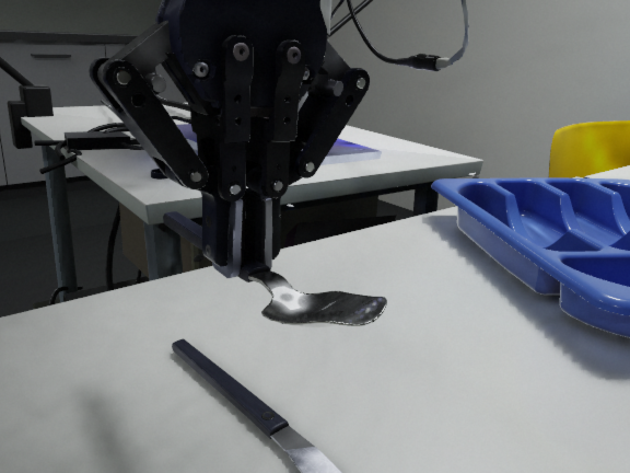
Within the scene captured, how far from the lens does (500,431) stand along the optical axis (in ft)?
1.027

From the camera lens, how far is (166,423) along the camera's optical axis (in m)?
0.308

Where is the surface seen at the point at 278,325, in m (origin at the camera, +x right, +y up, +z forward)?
(-0.028, -0.067, 0.416)

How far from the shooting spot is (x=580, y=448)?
303mm

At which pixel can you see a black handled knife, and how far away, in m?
[291, 438], 0.292 m

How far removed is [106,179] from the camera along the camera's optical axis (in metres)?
0.700

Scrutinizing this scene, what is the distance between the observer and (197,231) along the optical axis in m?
0.307

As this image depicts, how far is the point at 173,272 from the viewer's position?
2.285 feet

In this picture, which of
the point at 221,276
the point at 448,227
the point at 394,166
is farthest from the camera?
the point at 394,166

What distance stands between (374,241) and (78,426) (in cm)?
36.9

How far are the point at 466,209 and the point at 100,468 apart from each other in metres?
0.430

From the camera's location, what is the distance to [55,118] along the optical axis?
3.553ft

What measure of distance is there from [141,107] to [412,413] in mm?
229

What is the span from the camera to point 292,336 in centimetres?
40.2

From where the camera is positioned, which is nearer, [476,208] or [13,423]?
[13,423]

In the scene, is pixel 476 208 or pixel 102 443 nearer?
pixel 102 443

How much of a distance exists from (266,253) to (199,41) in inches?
3.93

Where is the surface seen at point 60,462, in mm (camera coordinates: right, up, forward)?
(-128, -113, 277)
